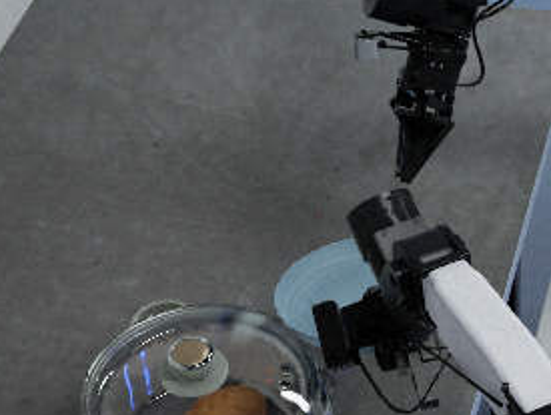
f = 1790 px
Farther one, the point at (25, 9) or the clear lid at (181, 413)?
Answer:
point at (25, 9)
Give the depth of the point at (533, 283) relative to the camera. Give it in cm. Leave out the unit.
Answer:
311
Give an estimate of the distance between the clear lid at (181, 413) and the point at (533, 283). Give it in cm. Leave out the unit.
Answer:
149
